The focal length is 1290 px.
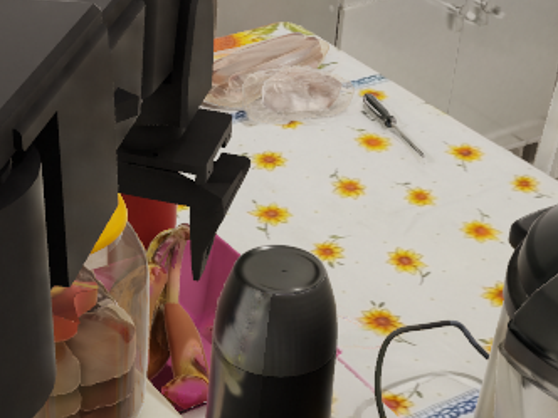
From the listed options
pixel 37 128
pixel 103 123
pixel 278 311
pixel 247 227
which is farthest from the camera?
pixel 247 227

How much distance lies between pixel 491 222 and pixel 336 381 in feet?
1.27

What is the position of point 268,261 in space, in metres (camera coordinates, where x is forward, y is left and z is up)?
(1.028, 0.009, -0.041)

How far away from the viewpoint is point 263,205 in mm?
1605

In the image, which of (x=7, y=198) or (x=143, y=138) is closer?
(x=7, y=198)

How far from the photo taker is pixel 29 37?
48.2 centimetres

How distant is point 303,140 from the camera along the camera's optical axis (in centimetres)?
175.9

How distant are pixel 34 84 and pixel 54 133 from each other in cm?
2.6

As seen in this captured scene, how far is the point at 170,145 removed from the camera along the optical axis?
75.1 centimetres

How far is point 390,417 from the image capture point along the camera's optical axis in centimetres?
127.7

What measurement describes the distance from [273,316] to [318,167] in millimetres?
721

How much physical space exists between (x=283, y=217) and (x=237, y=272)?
0.58 m

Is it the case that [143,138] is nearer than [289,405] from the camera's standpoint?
Yes

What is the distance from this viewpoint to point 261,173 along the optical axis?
5.490 feet

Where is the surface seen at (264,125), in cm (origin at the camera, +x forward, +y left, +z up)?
(178.9, 2.0, 11.6)

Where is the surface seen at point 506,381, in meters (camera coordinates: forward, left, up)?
(1.023, -0.178, -0.136)

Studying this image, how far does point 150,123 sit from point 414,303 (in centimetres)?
76.9

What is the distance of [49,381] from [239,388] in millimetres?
579

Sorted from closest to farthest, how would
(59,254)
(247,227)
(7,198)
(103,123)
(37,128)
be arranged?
(7,198), (37,128), (59,254), (103,123), (247,227)

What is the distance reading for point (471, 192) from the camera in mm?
1668

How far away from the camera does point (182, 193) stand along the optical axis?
74.7 cm

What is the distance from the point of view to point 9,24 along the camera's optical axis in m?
0.49

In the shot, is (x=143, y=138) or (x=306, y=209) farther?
(x=306, y=209)
